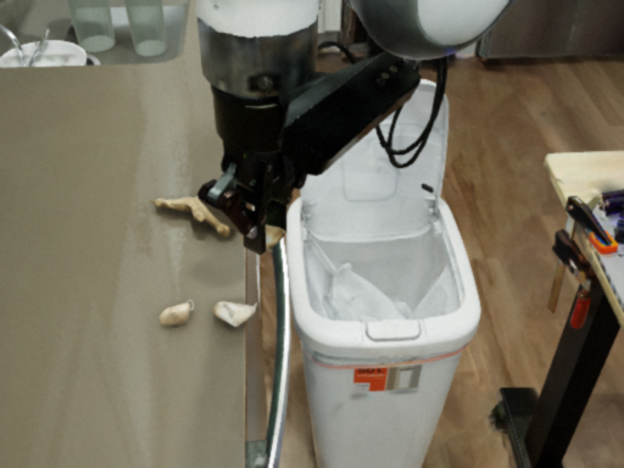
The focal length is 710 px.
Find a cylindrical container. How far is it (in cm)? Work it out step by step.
Location: (149, 17)
Edges: (130, 28), (164, 25)
Size in the image = √((164 - 130)² + (28 - 25)²) = 34 px
True size ≈ 6.9 cm
Distance = focal length · true size / size in the image = 710 · 6.9 / 34 = 144.1 cm
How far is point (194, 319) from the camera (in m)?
0.69
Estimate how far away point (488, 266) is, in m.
2.04
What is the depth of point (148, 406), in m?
0.61
